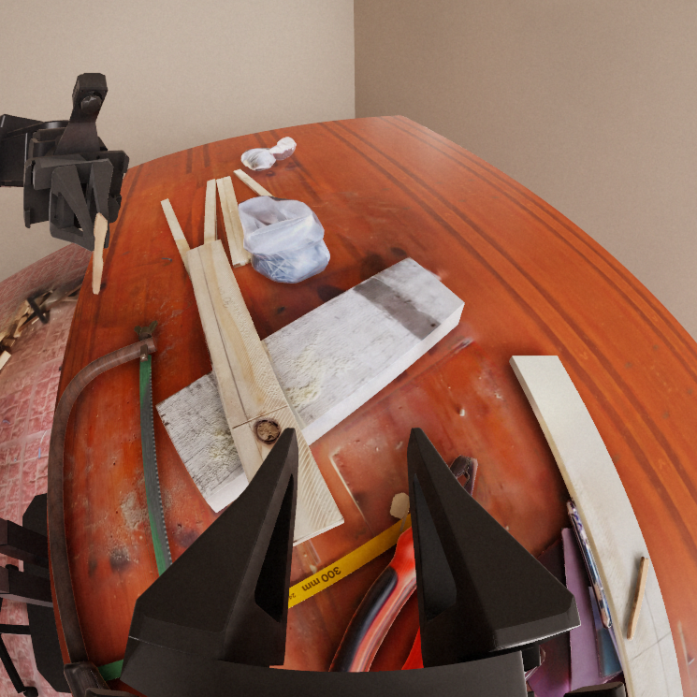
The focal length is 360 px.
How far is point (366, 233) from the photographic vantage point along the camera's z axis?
47.6 centimetres

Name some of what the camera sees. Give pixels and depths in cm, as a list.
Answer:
- grey weathered plank (352,368): 29.1 cm
- long plank (606,534): 20.2 cm
- green grey saw blade (148,444): 26.4 cm
- small wood offcut (99,237): 21.5 cm
- wooden board (225,316): 33.1 cm

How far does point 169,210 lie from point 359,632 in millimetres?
638

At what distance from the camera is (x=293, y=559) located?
8.72 inches

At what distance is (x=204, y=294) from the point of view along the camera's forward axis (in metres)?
0.362

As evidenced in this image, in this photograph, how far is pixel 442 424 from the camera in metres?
0.291

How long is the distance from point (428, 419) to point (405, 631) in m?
0.170

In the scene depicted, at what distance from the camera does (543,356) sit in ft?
1.037

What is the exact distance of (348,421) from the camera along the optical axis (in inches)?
11.59

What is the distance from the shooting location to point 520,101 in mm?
1213

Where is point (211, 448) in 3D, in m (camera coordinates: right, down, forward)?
(-0.100, 0.073, 0.245)

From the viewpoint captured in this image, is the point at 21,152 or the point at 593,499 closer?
the point at 593,499

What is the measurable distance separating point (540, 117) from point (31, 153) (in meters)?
1.678

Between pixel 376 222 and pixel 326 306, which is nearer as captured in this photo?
pixel 326 306

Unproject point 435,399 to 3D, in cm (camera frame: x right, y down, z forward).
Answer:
(7.6, 4.5, 30.7)

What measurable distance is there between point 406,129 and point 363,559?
94.7 centimetres

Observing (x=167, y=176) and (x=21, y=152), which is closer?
(x=21, y=152)

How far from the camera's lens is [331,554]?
22.4 cm
